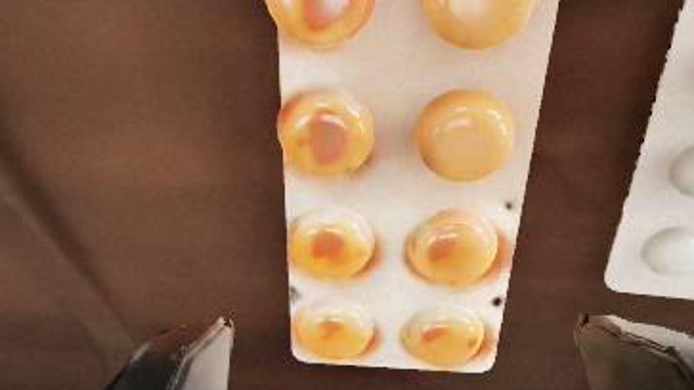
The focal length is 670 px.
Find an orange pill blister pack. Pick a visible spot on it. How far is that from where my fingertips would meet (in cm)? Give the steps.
Where the fingertips would meet: at (402, 325), depth ≈ 11.0 cm
Orange pill blister pack: at (362, 75), depth ≈ 11.2 cm
Forward = object depth - fingertip depth = 11.2 - 11.0 = 0.2 cm
Right of the fingertips ≈ -0.6 cm
Down from the fingertips ≈ -4.2 cm
Straight-line distance = √(forward² + right² + down²) = √(0.2² + (-0.6)² + (-4.2)²) = 4.2 cm
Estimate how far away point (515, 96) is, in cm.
11.2
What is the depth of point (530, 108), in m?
0.11
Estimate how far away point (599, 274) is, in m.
0.14
